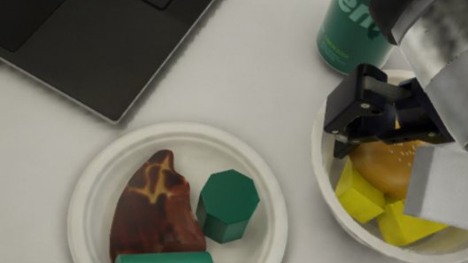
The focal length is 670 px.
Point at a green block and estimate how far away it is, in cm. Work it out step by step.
Pixel: (215, 210)
Edge pixels: (209, 238), (242, 173)
Apparent size = √((242 − 209)² + (238 − 173)²) = 73 px
Actual size ≈ 5.3 cm
Distance from the camera = focal length × actual size / apparent size = 670 × 5.3 / 73 = 48.6 cm
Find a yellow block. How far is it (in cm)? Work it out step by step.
Pixel: (365, 197)
Edge pixels: (340, 176), (377, 215)
Apparent size = √((377 − 340)² + (215 − 176)²) = 54 px
Actual size ≈ 4.1 cm
Distance from the camera = focal length × actual size / apparent size = 670 × 4.1 / 54 = 50.9 cm
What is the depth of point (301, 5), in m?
0.606
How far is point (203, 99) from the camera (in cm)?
53.6
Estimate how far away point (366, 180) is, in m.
0.492
